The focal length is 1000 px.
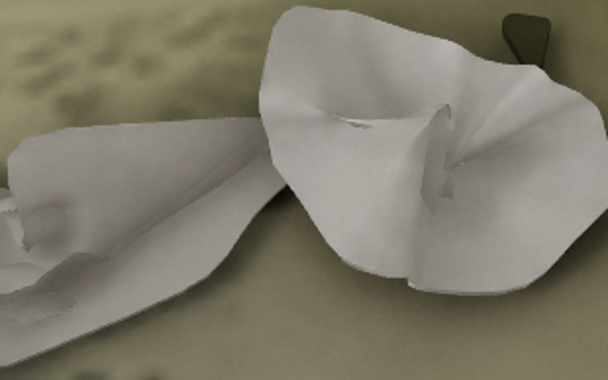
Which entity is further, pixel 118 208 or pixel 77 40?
pixel 77 40

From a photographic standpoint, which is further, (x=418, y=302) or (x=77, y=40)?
(x=77, y=40)

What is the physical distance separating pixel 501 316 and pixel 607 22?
0.197 ft

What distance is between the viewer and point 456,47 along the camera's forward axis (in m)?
0.168

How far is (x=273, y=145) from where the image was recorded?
154 mm

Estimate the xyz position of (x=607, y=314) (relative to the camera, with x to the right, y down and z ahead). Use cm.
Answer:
(4.6, 1.9, 15.0)

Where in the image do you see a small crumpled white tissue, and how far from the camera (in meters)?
[444,210], 0.155 meters

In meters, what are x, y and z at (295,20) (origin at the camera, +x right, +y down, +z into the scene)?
(-0.001, -0.026, 0.156)

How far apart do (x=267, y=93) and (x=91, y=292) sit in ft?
0.147

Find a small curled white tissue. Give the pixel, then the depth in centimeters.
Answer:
(69, 281), 16.4 centimeters

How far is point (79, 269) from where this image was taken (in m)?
0.165

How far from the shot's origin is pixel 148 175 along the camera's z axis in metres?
0.160

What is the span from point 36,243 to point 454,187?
6.6 centimetres

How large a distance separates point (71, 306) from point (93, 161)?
24mm

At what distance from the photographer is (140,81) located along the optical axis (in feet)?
0.608

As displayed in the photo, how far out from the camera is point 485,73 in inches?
6.61

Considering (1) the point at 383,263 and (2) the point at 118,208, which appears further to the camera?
(2) the point at 118,208

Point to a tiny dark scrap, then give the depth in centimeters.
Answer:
[520,32], 17.4 centimeters

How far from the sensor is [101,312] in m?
0.159

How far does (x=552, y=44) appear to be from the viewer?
176 mm
